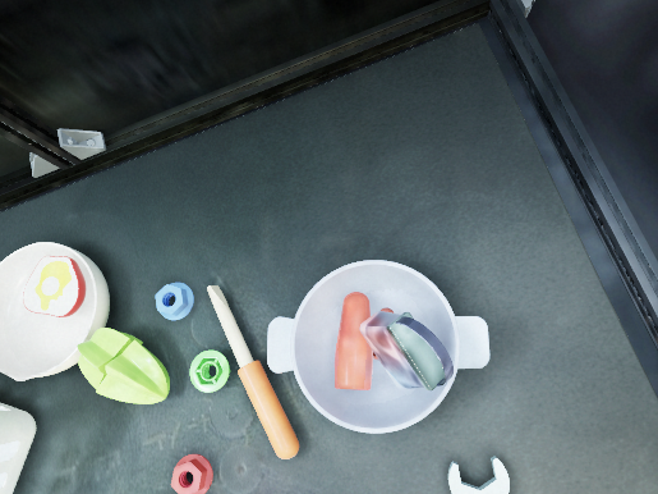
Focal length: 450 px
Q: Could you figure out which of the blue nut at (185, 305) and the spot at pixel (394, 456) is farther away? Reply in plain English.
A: The blue nut at (185, 305), I'd say.
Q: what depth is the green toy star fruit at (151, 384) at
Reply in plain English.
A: Estimated at 37 centimeters.
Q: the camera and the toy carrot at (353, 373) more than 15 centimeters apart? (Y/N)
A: Y.
